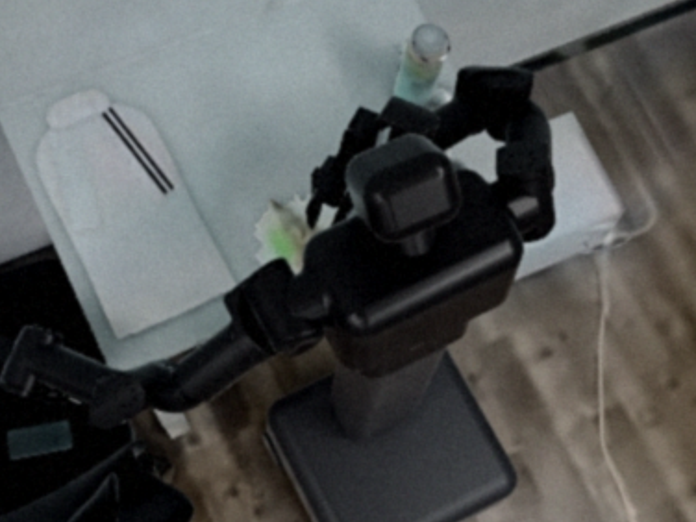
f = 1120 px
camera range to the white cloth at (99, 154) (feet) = 7.4
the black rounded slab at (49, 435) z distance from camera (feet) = 7.7
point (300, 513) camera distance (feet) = 9.2
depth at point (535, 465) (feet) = 9.4
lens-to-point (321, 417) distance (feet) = 8.7
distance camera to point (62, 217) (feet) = 7.3
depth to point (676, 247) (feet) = 10.3
